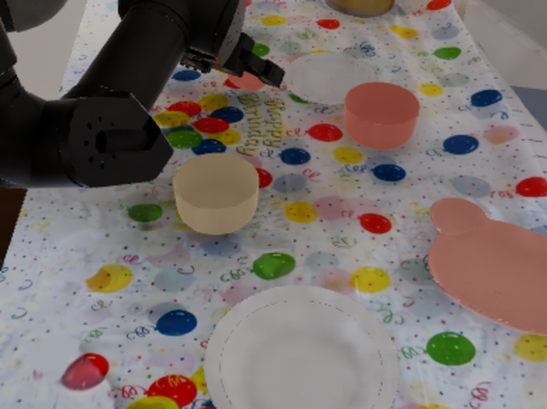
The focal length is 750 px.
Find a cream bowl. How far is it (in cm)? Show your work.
Position in the image: (208, 187)
Edge pixels: (174, 193), (257, 193)
Span in the image = 257 - 174 = 83 px
Real span ~ 10.1 cm
Distance from the camera = focal length * real span / span in the image = 750 * 10.1 / 83 = 91.3 cm
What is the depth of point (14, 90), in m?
0.593
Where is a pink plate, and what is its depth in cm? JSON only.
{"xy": [498, 276], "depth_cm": 88.9}
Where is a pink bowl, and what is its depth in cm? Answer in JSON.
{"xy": [381, 108], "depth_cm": 114.0}
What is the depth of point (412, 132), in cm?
107.4
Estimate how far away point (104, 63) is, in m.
0.728
